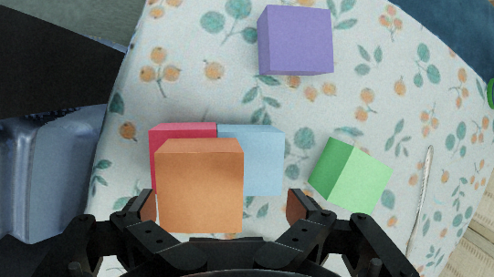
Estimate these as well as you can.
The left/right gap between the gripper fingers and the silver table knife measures 354 mm to the right.
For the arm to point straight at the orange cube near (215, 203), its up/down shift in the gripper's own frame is 19 mm down.
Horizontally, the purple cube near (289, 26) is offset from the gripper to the right.
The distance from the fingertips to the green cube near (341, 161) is 185 mm.
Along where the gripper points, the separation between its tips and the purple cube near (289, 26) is 107 mm.
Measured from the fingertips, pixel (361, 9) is 336 mm away.
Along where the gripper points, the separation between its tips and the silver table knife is 171 mm.
